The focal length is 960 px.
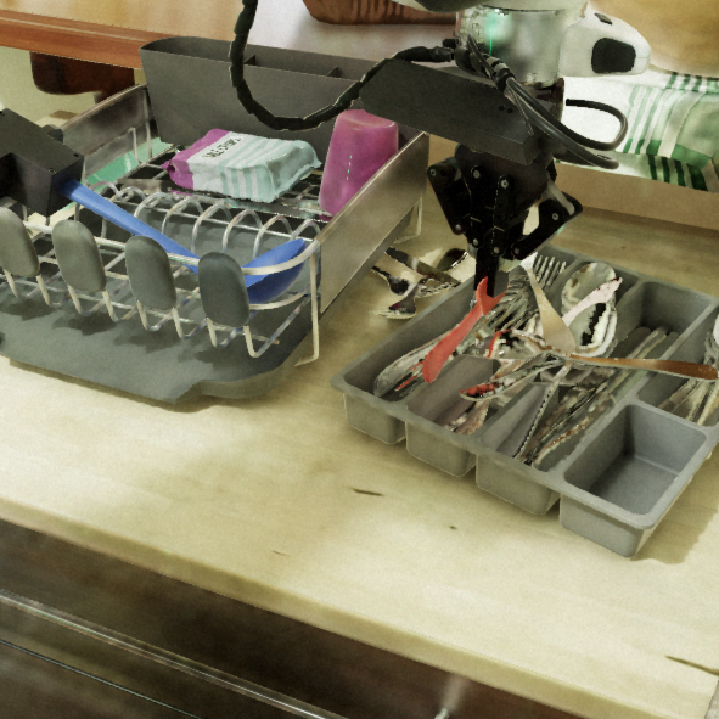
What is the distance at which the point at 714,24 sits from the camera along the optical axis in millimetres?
847

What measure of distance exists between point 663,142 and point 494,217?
0.23 meters

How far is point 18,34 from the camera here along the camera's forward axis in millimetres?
1122

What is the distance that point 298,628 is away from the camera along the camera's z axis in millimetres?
687

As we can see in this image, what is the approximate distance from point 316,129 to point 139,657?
52.6 centimetres

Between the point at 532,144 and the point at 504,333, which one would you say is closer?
the point at 532,144

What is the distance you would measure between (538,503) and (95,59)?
0.75 meters

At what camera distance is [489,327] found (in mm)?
814

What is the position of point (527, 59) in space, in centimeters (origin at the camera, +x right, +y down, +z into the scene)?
(11.0, -19.7, 63.9)

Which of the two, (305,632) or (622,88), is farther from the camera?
(622,88)

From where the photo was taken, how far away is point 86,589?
0.77 meters

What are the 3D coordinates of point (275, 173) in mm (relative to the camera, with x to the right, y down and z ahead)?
(-79, -174, 911)

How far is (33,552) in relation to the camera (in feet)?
2.53

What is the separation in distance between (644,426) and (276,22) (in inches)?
26.00

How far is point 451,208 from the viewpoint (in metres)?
0.76

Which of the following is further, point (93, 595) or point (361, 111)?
point (361, 111)

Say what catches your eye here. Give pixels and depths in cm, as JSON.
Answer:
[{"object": "grey rack", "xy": [197, 97], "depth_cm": 100.2}, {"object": "red utensil", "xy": [467, 323], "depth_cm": 73.4}]

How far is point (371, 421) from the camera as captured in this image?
71.7 centimetres
